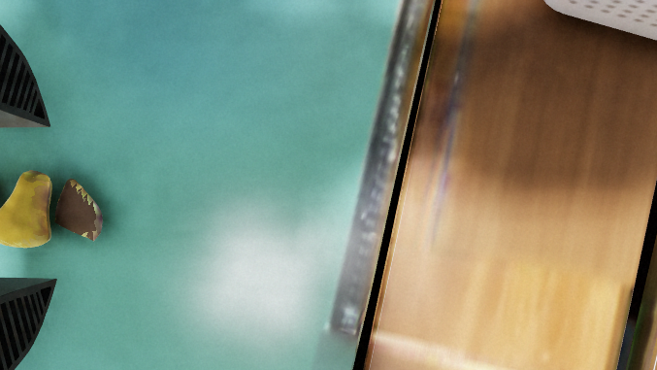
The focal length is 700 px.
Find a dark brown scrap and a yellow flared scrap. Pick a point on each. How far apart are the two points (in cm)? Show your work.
Dark brown scrap: pixel (77, 204), depth ≈ 19.2 cm
Yellow flared scrap: pixel (32, 189), depth ≈ 18.8 cm
Difference in the image plane ≈ 1.1 cm
Depth difference = 19.2 - 18.8 = 0.4 cm
Total distance = sqrt(difference in the image plane^2 + depth difference^2) = sqrt(1.1^2 + 0.4^2) = 1.2 cm
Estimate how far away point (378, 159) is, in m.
0.189
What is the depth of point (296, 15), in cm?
19.2
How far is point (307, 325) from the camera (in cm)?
19.1
